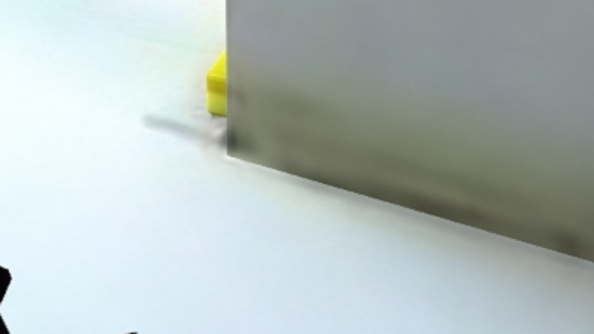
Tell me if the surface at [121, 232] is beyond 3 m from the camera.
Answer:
No.
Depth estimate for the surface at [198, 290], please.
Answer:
The depth is 1.074 m.
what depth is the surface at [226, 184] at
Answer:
It's roughly 1.136 m from the lens.
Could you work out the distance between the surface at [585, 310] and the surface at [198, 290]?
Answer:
The distance is about 0.147 m.
